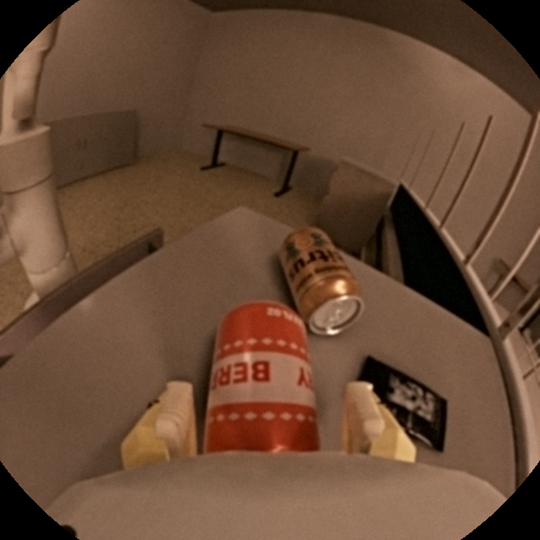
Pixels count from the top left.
Which is more close to camera, the orange can located at (319, 288) or the spot at (468, 369)? the orange can located at (319, 288)
I'd like the distance from the camera to the spot at (243, 351). Round it. roughly 12cm
What's the camera depth reading for the spot at (100, 364)? Round it. roughly 13cm
How far does the spot at (187, 359) lie from the point of view of this shot? Round it. roughly 16cm
Let me know the depth of the spot at (420, 226). Round it. roughly 130cm
which is nearer, the spot at (372, 273) or the spot at (339, 262) the spot at (339, 262)
Straight-line distance, the spot at (187, 359) to the orange can located at (319, 288)? Round it. roughly 12cm
How far is the spot at (372, 273) away from the spot at (243, 351)? Round it. roughly 29cm
